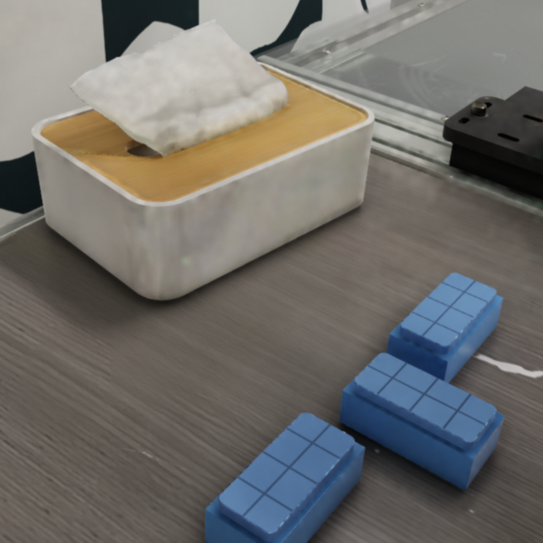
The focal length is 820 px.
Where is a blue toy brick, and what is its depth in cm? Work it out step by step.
Location: (392, 395)
Opposite edges: (354, 379), (490, 454)
Size in pixels = sqrt((490 - 354)^2 + (454 - 379)^2) = 155 px
Real size ≈ 6.6 cm
Distance = focal length * real size / size in pixels = 820 * 6.6 / 155 = 34.9 cm
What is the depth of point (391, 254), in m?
0.49
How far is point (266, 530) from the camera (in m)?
0.30
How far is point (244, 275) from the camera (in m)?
0.47
